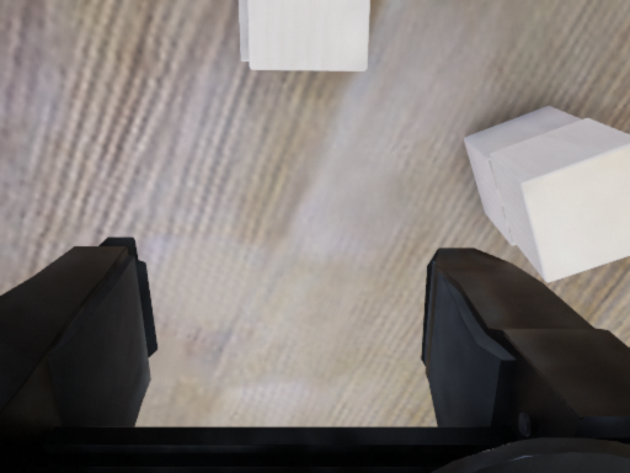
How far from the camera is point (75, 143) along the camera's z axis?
0.191m

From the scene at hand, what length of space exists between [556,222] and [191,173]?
0.120 m

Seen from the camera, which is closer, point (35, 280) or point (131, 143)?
point (35, 280)

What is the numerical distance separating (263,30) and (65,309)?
0.286 ft

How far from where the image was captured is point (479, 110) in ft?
0.609

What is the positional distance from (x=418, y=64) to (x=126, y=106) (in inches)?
3.86

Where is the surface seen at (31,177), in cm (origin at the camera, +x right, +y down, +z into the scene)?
(-10.0, -2.1, 19.6)

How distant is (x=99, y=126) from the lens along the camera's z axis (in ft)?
0.619

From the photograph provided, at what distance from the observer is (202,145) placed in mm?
191

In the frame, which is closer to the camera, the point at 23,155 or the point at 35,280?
the point at 35,280

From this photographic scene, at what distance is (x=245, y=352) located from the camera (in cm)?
22.3

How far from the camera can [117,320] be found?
0.083 meters

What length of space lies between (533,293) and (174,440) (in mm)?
52

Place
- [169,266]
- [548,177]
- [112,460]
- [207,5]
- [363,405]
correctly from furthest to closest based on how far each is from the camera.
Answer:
[363,405]
[169,266]
[207,5]
[548,177]
[112,460]

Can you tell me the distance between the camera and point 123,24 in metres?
0.176

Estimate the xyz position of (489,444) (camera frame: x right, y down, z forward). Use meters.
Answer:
(0.020, 0.023, 0.063)

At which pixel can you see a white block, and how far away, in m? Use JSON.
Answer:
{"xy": [562, 238], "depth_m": 0.138}

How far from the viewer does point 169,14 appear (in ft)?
0.575
